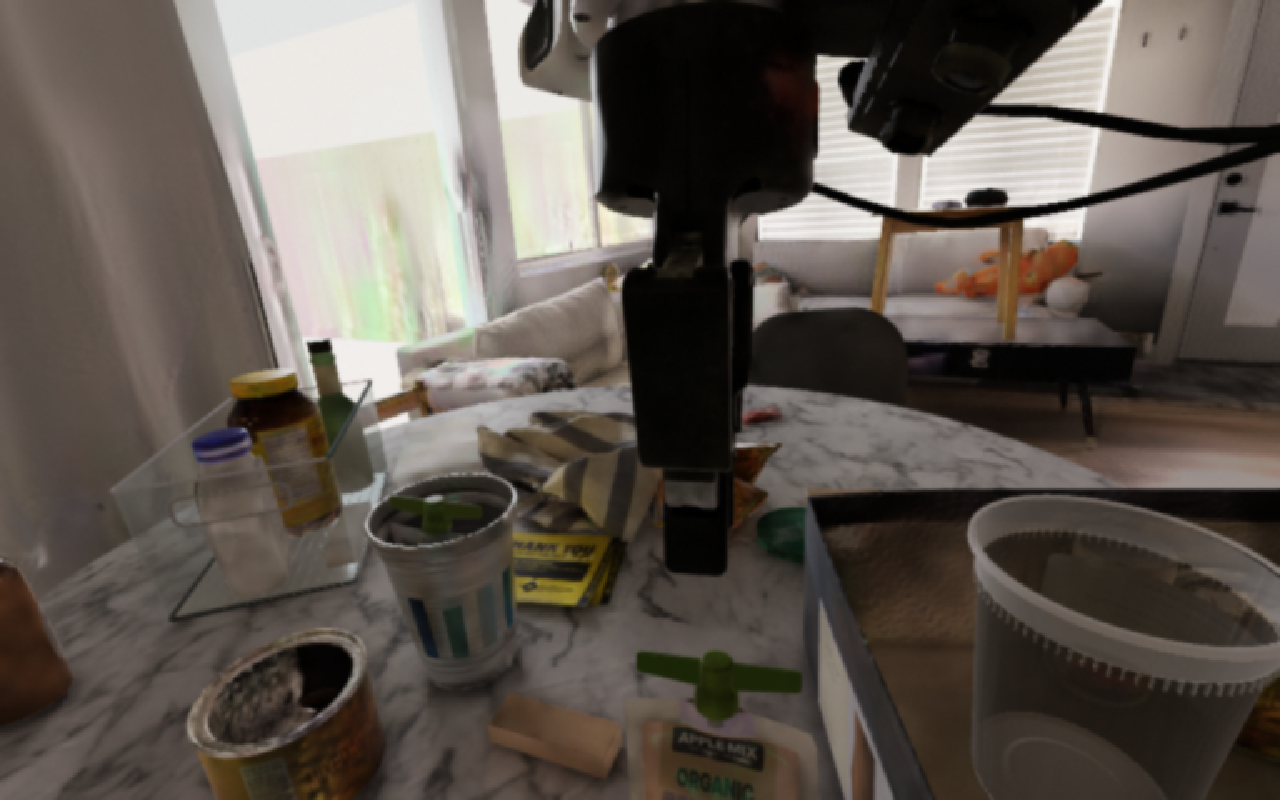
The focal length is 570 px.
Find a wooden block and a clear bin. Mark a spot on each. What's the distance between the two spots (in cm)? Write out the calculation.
Wooden block: at (542, 727), depth ~ 33.3 cm
Clear bin: at (290, 564), depth ~ 48.1 cm
Offset across the image ~ 24.3 cm
Depth offset = 48.1 - 33.3 = 14.8 cm
Straight-line distance = sqrt(offset across the image**2 + depth offset**2) = sqrt(24.3**2 + 14.8**2) = 28.5 cm
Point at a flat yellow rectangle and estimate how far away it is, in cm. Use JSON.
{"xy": [560, 572], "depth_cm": 49.7}
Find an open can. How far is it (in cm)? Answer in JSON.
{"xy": [312, 739], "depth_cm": 28.9}
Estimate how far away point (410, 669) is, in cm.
40.3
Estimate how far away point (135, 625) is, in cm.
46.8
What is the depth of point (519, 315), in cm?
207.5
